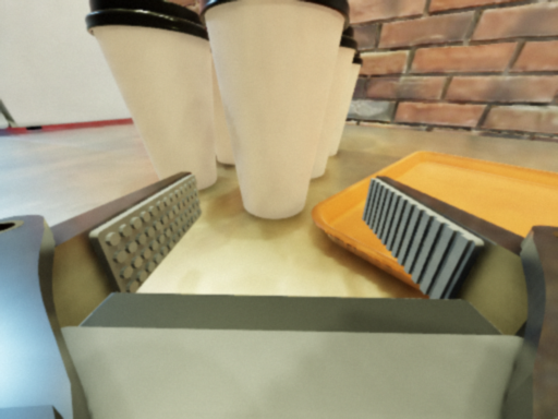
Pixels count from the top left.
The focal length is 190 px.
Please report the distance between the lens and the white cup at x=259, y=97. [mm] 112
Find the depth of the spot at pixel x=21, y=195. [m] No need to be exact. 0.19
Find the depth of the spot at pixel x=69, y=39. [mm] 490
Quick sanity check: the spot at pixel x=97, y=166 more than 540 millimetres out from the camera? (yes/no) no
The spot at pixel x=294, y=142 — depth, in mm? 130
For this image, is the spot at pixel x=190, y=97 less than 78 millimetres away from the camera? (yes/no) no
